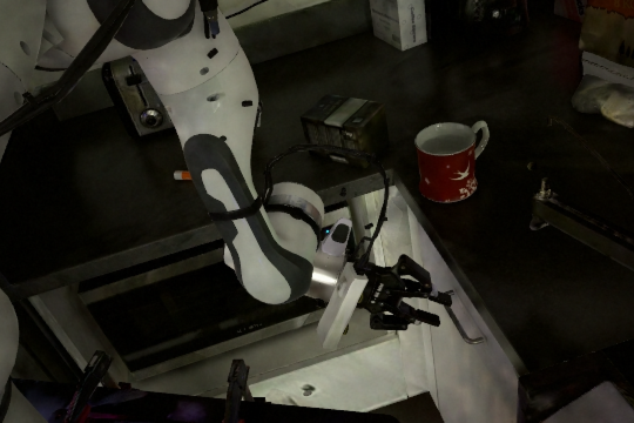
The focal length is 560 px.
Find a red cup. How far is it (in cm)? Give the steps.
Pixel: (445, 161)
Edges: (451, 122), (454, 202)
Apparent size = √((454 - 451)² + (202 - 122)²) = 80 px
True size ≈ 12.9 cm
Distance = focal length × true size / apparent size = 560 × 12.9 / 80 = 90.3 cm
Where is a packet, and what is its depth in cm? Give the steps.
Pixel: (629, 96)
Edges: (605, 118), (622, 65)
Apparent size = √((622 - 605)² + (118 - 65)²) = 56 px
True size ≈ 9.2 cm
Distance = focal length × true size / apparent size = 560 × 9.2 / 56 = 92.0 cm
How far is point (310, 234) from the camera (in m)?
0.739
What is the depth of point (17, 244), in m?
1.033
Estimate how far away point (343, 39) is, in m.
1.484
